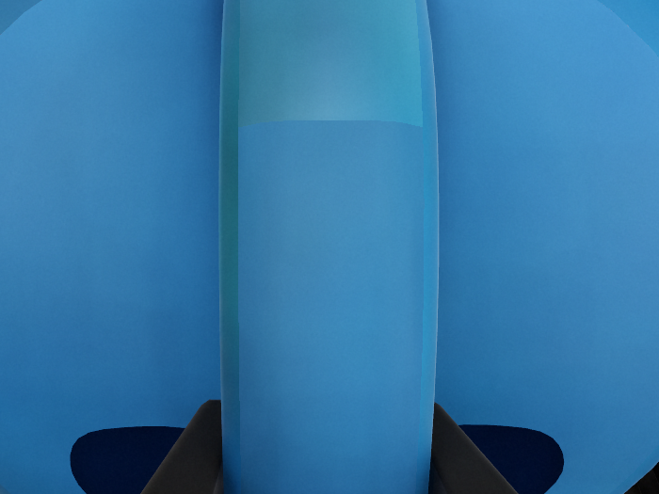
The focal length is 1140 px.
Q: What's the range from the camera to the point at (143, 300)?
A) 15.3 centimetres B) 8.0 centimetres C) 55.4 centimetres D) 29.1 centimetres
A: A
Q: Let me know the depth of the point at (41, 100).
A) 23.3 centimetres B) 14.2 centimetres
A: B
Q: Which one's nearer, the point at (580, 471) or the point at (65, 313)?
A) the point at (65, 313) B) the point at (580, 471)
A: A
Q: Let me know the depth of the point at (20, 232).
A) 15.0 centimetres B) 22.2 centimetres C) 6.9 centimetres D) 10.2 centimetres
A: A
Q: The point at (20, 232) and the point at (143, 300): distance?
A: 1.9 centimetres.
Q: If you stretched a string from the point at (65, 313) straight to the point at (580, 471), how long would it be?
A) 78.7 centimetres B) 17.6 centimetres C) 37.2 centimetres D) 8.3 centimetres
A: D
